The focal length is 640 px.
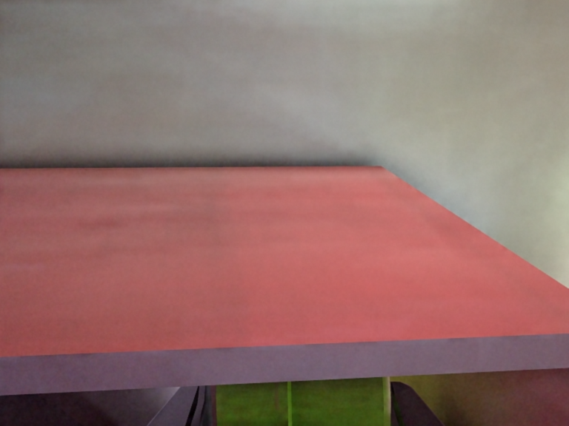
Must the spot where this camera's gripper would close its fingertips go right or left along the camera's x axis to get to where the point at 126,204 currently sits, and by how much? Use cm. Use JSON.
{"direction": "left", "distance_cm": 2.6}

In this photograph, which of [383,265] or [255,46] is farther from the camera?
[255,46]

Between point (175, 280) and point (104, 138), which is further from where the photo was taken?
point (104, 138)

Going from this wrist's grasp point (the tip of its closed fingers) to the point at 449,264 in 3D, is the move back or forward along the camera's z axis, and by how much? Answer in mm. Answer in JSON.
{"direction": "back", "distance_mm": 21}

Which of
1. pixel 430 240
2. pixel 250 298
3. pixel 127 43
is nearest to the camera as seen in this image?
pixel 250 298

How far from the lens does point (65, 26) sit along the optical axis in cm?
12.5

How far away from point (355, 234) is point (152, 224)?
0.029 m

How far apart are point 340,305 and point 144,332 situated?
0.019 m

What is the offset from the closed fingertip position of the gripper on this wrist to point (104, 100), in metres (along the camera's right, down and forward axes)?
(-0.037, -0.054, 0.032)

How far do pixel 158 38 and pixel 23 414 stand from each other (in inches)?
2.93

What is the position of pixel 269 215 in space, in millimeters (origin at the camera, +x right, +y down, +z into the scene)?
(-2, 0, 97)

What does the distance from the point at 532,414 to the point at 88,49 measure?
4.02 inches

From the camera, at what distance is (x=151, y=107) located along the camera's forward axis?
0.428 feet

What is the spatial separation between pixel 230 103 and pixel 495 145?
0.195 feet

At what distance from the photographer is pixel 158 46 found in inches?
5.03

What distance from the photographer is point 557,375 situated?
0.065 meters

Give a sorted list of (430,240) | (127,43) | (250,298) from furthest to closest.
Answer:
(127,43) → (430,240) → (250,298)

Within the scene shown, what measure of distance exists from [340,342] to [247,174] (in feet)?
0.246

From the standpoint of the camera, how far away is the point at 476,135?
0.141 m

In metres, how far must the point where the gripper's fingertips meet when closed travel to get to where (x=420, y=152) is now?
0.068

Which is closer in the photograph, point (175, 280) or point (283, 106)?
point (175, 280)

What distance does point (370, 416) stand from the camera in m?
0.074

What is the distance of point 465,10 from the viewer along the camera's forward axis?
5.25 inches

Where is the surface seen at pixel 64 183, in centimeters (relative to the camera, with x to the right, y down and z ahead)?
(-4.0, -0.5, 11.6)

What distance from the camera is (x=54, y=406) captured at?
0.090 m

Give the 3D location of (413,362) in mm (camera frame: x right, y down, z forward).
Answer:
(11, 13, 57)

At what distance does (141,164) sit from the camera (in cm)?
13.3
